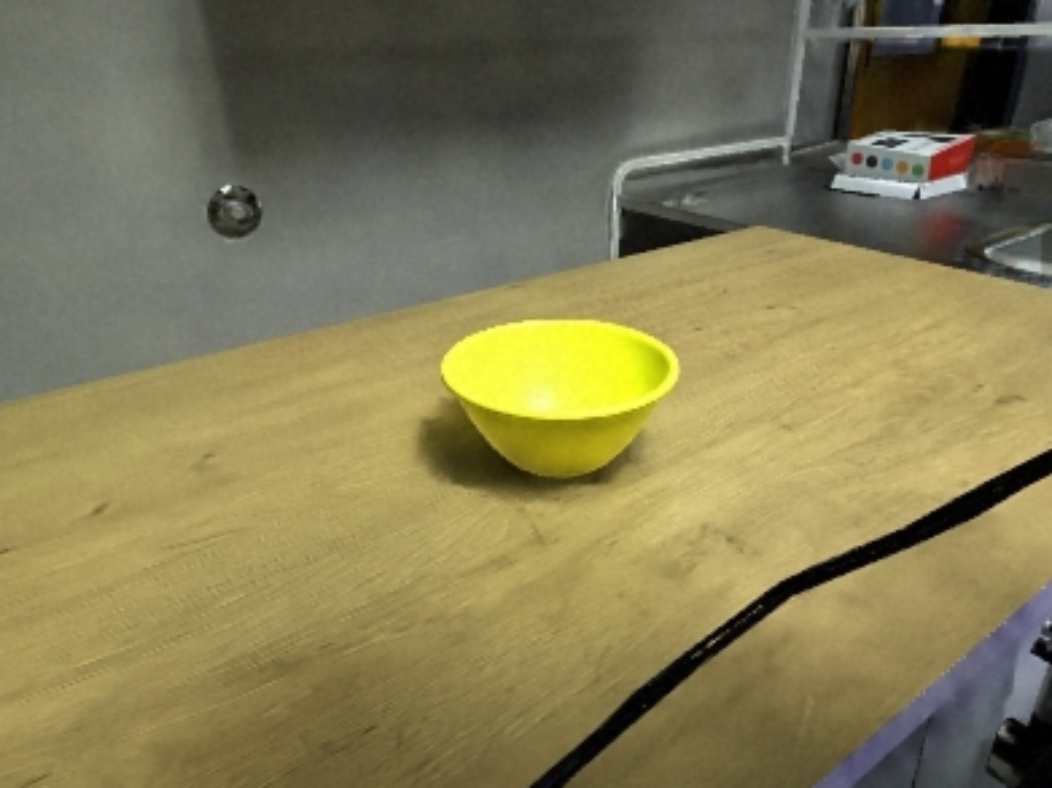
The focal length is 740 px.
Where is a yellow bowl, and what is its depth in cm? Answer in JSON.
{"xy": [598, 402], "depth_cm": 59.3}
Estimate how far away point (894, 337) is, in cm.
74.8
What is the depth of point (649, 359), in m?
0.563
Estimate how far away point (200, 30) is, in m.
0.978
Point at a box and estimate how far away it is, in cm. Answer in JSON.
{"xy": [905, 189], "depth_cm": 136.7}
